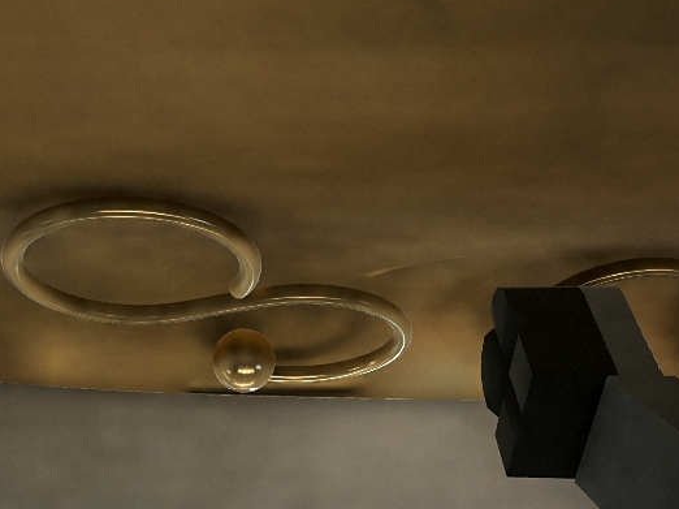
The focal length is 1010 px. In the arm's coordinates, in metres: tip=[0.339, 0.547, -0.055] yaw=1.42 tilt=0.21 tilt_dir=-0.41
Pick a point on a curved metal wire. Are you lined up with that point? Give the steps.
Curved metal wire: at (602, 277)
Going straight down, the gripper lands at: (219, 232)
Offset right in the picture ≈ 0.058 m
Offset up in the picture ≈ -0.013 m
Picture right, in the arm's axes = (cos(yaw), sin(yaw)) = (cos(1.42), sin(1.42)) = (0.150, 0.989)
Picture up, in the arm's axes = (-sin(yaw), cos(yaw)) = (-0.989, 0.150)
Move = offset right * picture right + offset up * picture up = 0.058 * (0.150, 0.989) + (-0.013) * (-0.989, 0.150) = (0.022, 0.055) m
Target = tip + move = (0.339, 0.547) + (0.022, 0.055) = (0.361, 0.602) m
Length of the move = sqrt(0.022^2 + 0.055^2) = 0.059 m
Lined up (within 0.02 m)? 0.059 >= 0.02, so no
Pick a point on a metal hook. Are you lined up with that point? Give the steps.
Metal hook: at (236, 350)
Going straight down, the gripper lands at: (219, 232)
Offset right in the picture ≈ 0.002 m
Offset up in the picture ≈ -0.031 m
Picture right, in the arm's axes = (cos(yaw), sin(yaw)) = (cos(1.42), sin(1.42)) = (0.150, 0.989)
Picture up, in the arm's axes = (-sin(yaw), cos(yaw)) = (-0.989, 0.150)
Move = offset right * picture right + offset up * picture up = 0.002 * (0.150, 0.989) + (-0.031) * (-0.989, 0.150) = (0.031, -0.003) m
Target = tip + move = (0.339, 0.547) + (0.031, -0.003) = (0.370, 0.544) m
Length of the move = sqrt(0.031^2 + (-0.003)^2) = 0.031 m
Lined up (within 0.02 m)? 0.031 >= 0.02, so no
